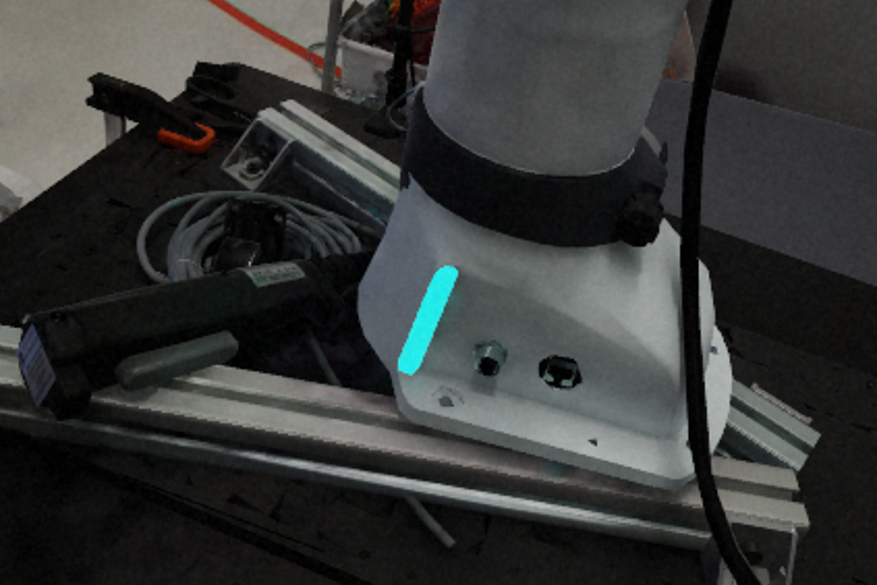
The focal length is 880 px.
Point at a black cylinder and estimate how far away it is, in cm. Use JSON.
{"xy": [46, 353], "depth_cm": 40.9}
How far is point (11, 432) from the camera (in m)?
0.470
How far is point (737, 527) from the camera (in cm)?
46.1
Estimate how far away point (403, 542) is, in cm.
46.0
